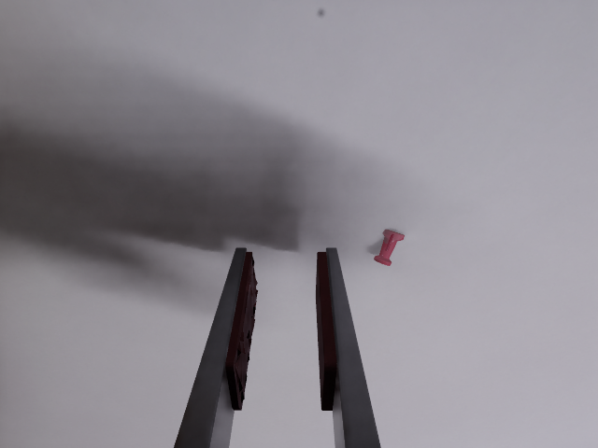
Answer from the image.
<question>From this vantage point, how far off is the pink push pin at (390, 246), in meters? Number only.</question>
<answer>0.141</answer>
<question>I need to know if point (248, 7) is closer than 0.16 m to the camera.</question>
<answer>Yes</answer>
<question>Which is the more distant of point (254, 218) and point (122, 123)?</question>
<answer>point (254, 218)</answer>
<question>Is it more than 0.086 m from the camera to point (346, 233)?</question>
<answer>Yes</answer>
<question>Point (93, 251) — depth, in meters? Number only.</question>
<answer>0.147</answer>
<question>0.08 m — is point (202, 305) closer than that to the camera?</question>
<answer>No</answer>
